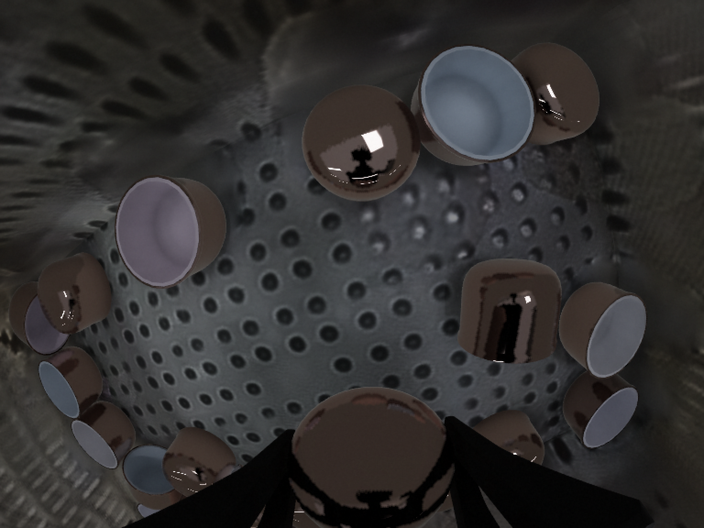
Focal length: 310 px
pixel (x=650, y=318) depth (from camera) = 5 inches
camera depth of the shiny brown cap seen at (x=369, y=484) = 3 inches
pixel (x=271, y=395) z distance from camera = 8 inches
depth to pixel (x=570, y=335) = 6 inches
